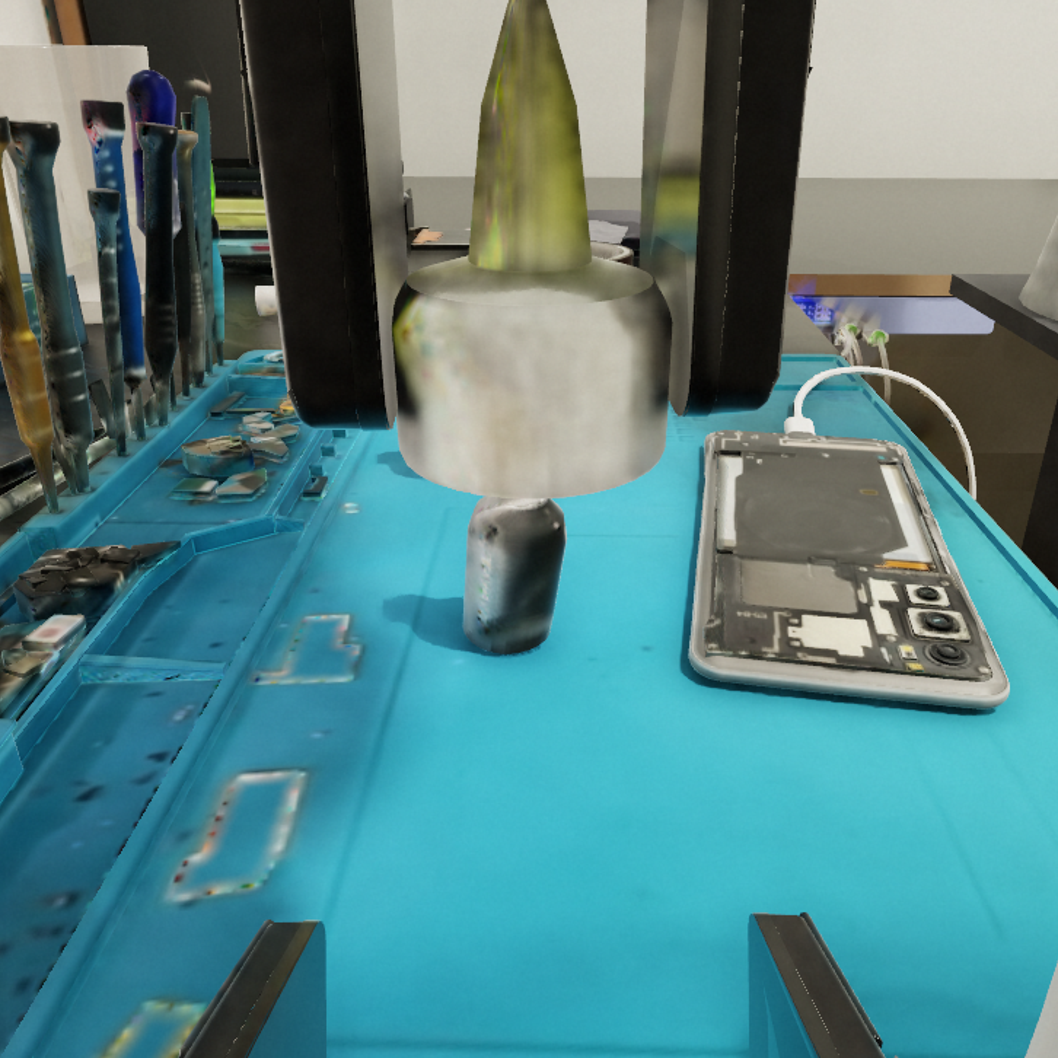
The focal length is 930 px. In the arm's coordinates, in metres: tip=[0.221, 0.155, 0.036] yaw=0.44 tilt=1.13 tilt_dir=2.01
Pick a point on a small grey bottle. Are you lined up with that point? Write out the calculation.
Small grey bottle: at (529, 539)
Going straight down, the gripper lands: below the image
Error right in the image: about -0.005 m
Error up in the image: about 0.117 m
Image right, in the arm's axes = (cos(yaw), sin(yaw)) = (cos(0.44), sin(0.44)) = (0.905, 0.426)
Image up, in the arm's axes = (-sin(yaw), cos(yaw)) = (-0.426, 0.905)
Move = error right * image right + error up * image up = -0.005 * (0.905, 0.426) + 0.117 * (-0.426, 0.905) = (-0.054, 0.104) m
Target = tip + move = (0.221, 0.155) + (-0.054, 0.104) = (0.167, 0.259) m
Distance to move = sqrt((-0.054)^2 + 0.104^2) = 0.117 m
Lined up (within 0.02 m)? 0.117 >= 0.02, so no
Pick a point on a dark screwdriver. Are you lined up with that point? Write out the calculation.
Dark screwdriver: at (165, 136)
Going straight down, the gripper lands: below the image
Error right in the image: about -0.128 m
Error up in the image: about 0.256 m
Image right, in the arm's axes = (cos(yaw), sin(yaw)) = (cos(0.44), sin(0.44)) = (0.905, 0.426)
Image up, in the arm's axes = (-sin(yaw), cos(yaw)) = (-0.426, 0.905)
Move = error right * image right + error up * image up = -0.128 * (0.905, 0.426) + 0.256 * (-0.426, 0.905) = (-0.225, 0.177) m
Target = tip + move = (0.221, 0.155) + (-0.225, 0.177) = (-0.004, 0.332) m
Distance to move = sqrt((-0.225)^2 + 0.177^2) = 0.286 m
Lined up (within 0.02 m)? 0.286 >= 0.02, so no
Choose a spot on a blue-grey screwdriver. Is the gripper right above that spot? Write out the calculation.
Blue-grey screwdriver: at (32, 158)
Going straight down, the gripper lands: below the image
Error right in the image: about -0.141 m
Error up in the image: about 0.193 m
Image right, in the arm's axes = (cos(yaw), sin(yaw)) = (cos(0.44), sin(0.44)) = (0.905, 0.426)
Image up, in the arm's axes = (-sin(yaw), cos(yaw)) = (-0.426, 0.905)
Move = error right * image right + error up * image up = -0.141 * (0.905, 0.426) + 0.193 * (-0.426, 0.905) = (-0.210, 0.115) m
Target = tip + move = (0.221, 0.155) + (-0.210, 0.115) = (0.011, 0.270) m
Distance to move = sqrt((-0.210)^2 + 0.115^2) = 0.239 m
Lined up (within 0.02 m)? 0.239 >= 0.02, so no
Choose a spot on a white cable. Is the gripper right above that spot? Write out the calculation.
White cable: at (953, 423)
Going straight down, the gripper lands: below the image
Error right in the image: about 0.187 m
Error up in the image: about 0.332 m
Image right, in the arm's axes = (cos(yaw), sin(yaw)) = (cos(0.44), sin(0.44)) = (0.905, 0.426)
Image up, in the arm's axes = (-sin(yaw), cos(yaw)) = (-0.426, 0.905)
Move = error right * image right + error up * image up = 0.187 * (0.905, 0.426) + 0.332 * (-0.426, 0.905) = (0.028, 0.380) m
Target = tip + move = (0.221, 0.155) + (0.028, 0.380) = (0.249, 0.535) m
Distance to move = sqrt(0.028^2 + 0.380^2) = 0.381 m
Lined up (within 0.02 m)? 0.381 >= 0.02, so no
